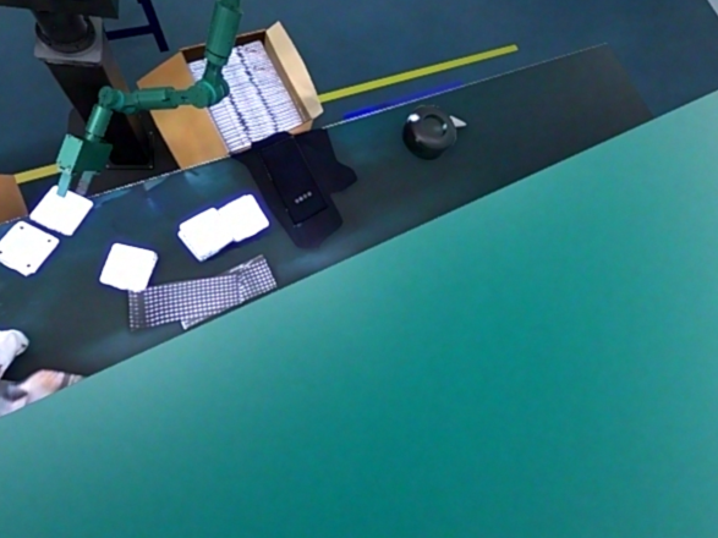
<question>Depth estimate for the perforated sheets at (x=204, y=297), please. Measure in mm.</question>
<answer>1172 mm</answer>
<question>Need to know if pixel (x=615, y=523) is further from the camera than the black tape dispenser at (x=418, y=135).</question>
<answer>nope</answer>
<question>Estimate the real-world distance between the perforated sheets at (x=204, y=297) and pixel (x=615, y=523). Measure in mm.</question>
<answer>1135 mm</answer>
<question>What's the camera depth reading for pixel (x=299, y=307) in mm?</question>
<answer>681 mm</answer>
